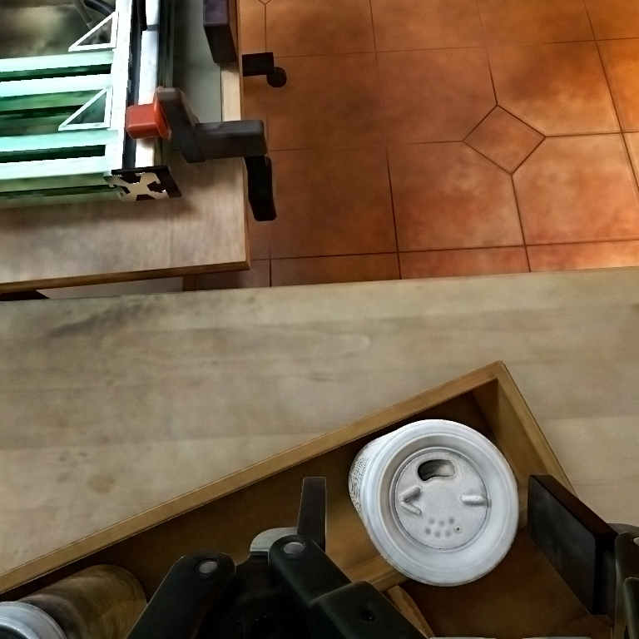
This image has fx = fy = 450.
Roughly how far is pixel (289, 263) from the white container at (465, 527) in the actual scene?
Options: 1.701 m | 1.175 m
1.175 m
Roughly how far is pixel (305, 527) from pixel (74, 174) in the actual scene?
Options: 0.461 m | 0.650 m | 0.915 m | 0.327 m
0.327 m
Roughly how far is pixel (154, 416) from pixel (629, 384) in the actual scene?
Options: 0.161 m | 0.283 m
0.283 m
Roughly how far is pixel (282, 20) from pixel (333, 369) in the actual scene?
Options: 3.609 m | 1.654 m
1.654 m
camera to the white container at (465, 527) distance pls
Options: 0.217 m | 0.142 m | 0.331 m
0.142 m
